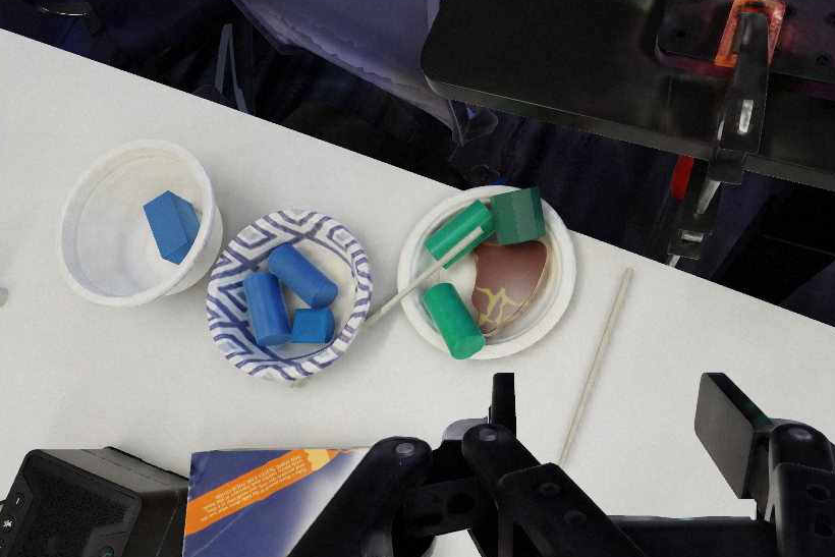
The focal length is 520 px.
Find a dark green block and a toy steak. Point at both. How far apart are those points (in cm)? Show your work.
Dark green block: pixel (518, 227), depth ≈ 41.6 cm
Toy steak: pixel (503, 302), depth ≈ 43.3 cm
Difference in the image plane ≈ 6.0 cm
Depth difference = 43.3 - 41.6 = 1.7 cm
Total distance = √(difference in the image plane² + depth difference²) = √(6.0² + 1.7²) = 6.2 cm
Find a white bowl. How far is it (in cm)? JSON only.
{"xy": [110, 219], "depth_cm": 50.2}
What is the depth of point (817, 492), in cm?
9.2
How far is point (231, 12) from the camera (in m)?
1.346
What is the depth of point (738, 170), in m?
0.267
